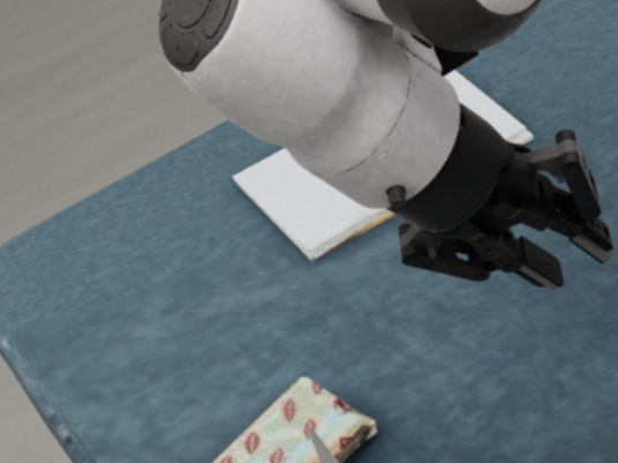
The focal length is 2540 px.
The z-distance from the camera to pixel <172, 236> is 2.10 metres.
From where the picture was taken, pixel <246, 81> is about 1.35 metres away.
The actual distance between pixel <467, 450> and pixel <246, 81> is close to 0.53 metres.
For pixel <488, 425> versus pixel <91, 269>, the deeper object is pixel <91, 269>.
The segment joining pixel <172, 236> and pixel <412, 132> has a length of 0.71 metres.
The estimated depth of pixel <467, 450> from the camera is 1.80 metres.
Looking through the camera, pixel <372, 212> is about 2.03 metres away.
